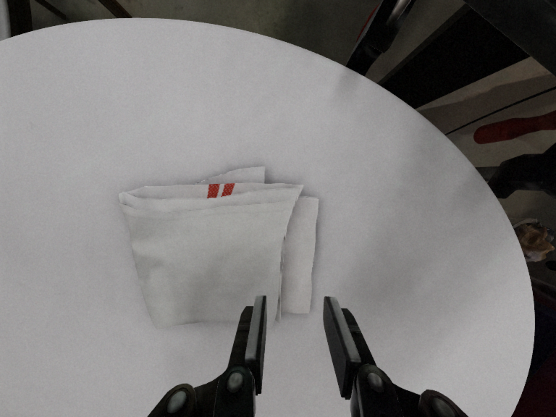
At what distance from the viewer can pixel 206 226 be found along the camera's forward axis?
0.155m

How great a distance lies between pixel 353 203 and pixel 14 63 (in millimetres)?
327

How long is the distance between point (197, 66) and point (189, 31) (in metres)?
0.025

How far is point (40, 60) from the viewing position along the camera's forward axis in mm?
143

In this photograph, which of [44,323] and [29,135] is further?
[44,323]

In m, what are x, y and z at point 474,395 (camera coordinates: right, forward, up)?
(0.277, 0.236, -0.263)

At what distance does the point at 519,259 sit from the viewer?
18.6cm

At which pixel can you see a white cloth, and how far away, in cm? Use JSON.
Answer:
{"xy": [239, 239], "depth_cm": 15.8}

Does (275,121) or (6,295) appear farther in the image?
(6,295)

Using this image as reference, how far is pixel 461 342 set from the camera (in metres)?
0.214

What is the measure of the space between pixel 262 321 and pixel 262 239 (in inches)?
3.10

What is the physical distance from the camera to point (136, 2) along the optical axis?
0.714m

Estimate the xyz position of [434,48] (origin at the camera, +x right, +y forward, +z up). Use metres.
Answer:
(0.194, 0.208, 0.197)

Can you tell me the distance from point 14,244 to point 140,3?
1.095 metres

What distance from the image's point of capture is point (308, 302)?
0.191 meters

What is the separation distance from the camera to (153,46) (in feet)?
0.462

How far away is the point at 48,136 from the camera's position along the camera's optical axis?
0.158 m
